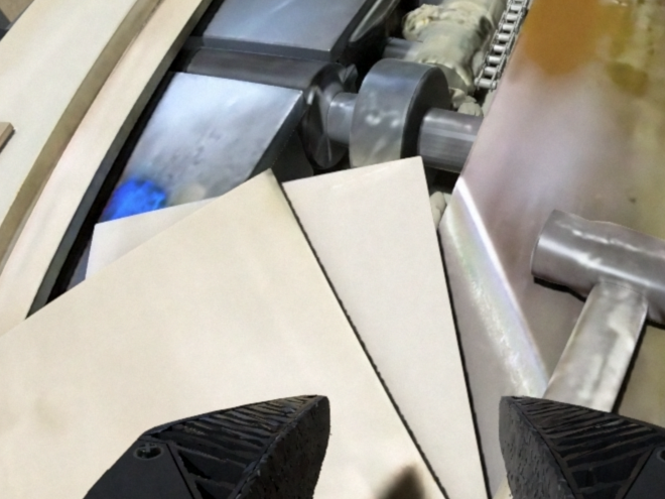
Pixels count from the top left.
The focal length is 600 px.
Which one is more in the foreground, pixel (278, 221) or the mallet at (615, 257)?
the mallet at (615, 257)
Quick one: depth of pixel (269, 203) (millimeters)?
291 mm
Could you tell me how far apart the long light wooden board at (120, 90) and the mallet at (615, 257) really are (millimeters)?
344 mm
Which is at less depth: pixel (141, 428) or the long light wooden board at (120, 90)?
pixel (141, 428)
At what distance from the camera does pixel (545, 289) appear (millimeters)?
262 mm
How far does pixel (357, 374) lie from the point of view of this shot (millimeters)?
234 mm
